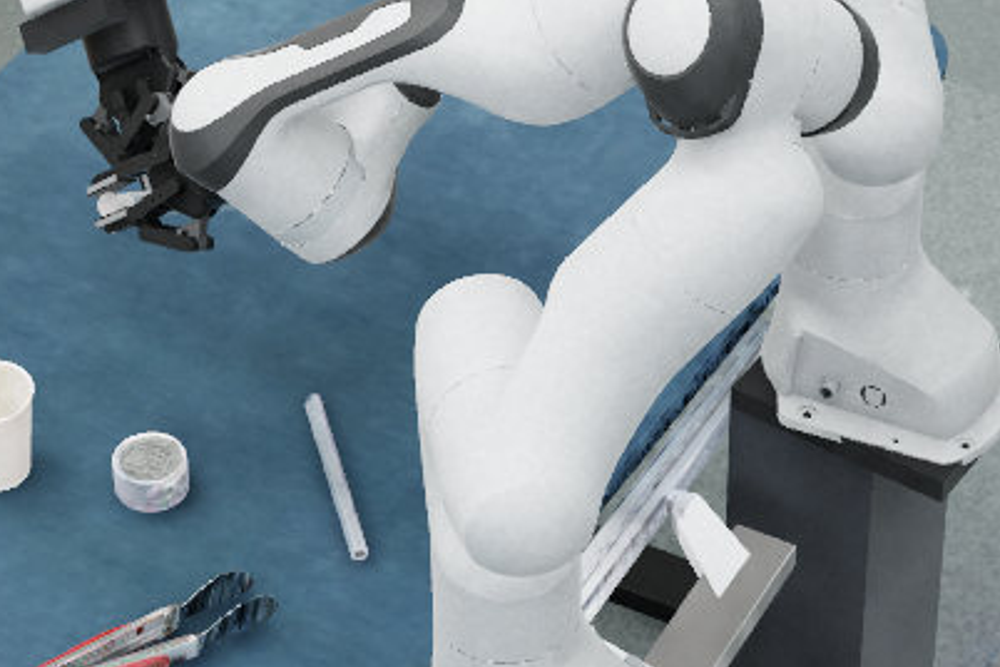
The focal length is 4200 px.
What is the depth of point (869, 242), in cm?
335.8
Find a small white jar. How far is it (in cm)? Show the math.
Pixel: (138, 471)
Edges: (111, 467), (189, 467)
Size in pixels = 189 - 111 = 78 px
True size ~ 6.2 cm
Distance = focal length * true size / size in pixels = 4200 * 6.2 / 78 = 333.8 cm
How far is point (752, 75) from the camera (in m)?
2.817
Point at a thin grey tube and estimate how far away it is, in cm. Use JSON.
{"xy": [349, 526], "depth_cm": 338.1}
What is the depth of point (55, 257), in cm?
364.2
